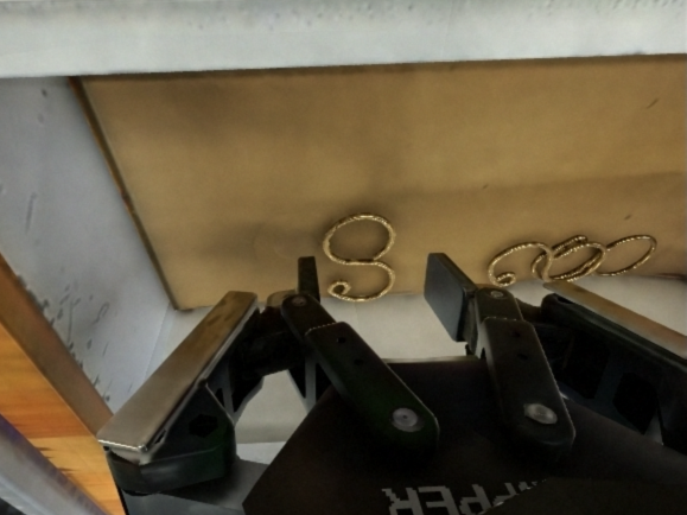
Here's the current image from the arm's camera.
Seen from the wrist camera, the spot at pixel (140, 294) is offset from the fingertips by 10.7 cm to the left.
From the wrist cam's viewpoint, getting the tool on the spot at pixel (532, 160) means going up.
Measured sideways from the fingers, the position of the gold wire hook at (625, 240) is 15.5 cm to the right.
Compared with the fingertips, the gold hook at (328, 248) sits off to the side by 1.6 cm to the left.
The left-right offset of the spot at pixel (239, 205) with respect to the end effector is 5.9 cm to the left.
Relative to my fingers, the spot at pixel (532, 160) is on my right.
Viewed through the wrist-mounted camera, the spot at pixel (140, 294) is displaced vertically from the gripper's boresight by 1.6 cm down.
